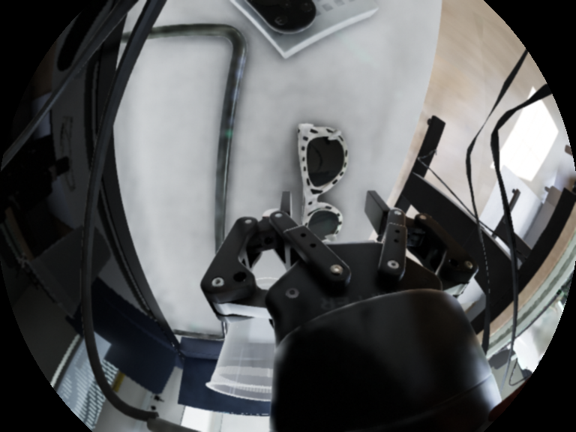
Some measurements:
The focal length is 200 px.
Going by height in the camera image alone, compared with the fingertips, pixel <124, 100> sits higher.
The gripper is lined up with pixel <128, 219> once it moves 24.1 cm left and 3.3 cm down.
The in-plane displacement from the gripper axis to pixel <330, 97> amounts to 0.2 cm left and 8.4 cm up.
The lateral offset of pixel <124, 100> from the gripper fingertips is 19.8 cm left.
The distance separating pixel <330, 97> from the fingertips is 8.5 cm.
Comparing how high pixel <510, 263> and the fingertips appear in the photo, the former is lower.
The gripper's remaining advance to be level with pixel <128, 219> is 0.7 cm.
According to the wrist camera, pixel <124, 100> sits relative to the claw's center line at 10.6 cm up.
